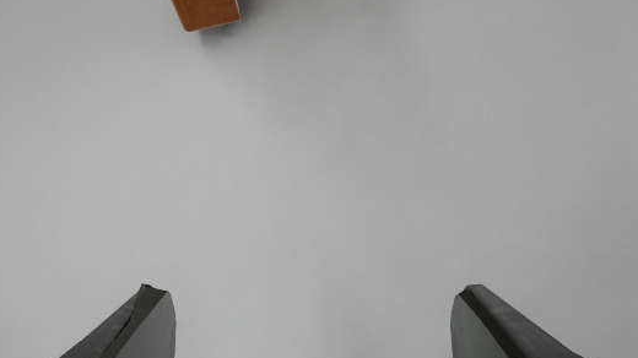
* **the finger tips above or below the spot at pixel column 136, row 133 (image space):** below
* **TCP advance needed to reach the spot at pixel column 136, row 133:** 15.3 centimetres
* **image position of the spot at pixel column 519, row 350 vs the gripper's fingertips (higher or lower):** lower
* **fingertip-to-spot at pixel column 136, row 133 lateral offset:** 6.2 centimetres to the left
